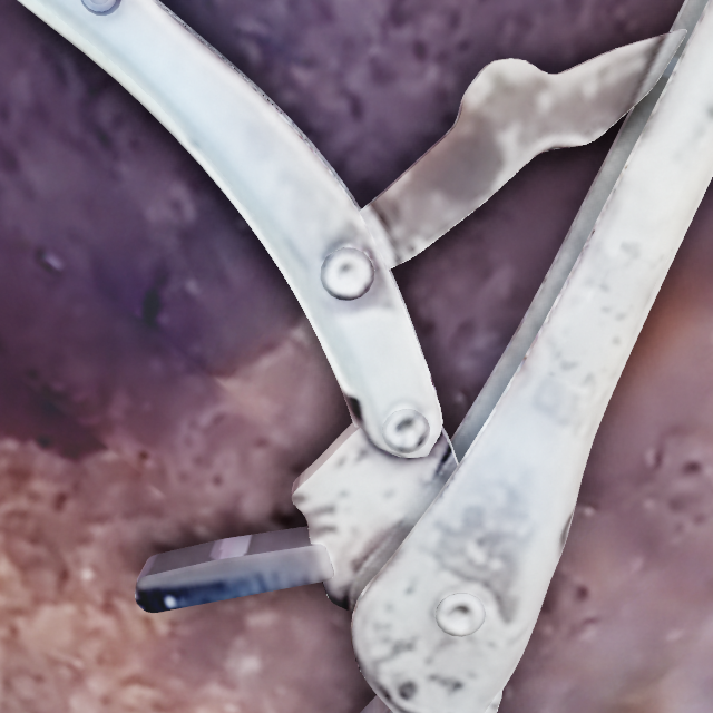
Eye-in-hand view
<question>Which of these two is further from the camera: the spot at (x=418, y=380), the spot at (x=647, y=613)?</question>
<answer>The spot at (x=647, y=613).</answer>
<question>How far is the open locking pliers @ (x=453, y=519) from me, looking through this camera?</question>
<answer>~148mm.</answer>
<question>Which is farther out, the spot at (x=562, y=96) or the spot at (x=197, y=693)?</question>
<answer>The spot at (x=197, y=693).</answer>
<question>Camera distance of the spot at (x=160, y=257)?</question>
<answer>~151mm.</answer>
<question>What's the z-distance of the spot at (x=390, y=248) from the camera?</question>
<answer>~141mm.</answer>
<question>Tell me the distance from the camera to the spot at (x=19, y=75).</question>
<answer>~143mm.</answer>
